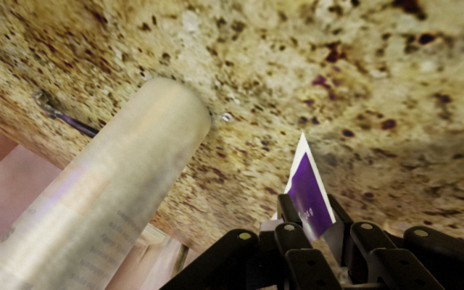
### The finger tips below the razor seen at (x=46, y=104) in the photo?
yes

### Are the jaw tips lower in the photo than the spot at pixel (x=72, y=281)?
no

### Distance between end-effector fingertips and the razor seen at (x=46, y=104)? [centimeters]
26.2

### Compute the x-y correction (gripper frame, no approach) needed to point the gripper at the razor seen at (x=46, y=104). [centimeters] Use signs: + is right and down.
[-22.6, -5.0]

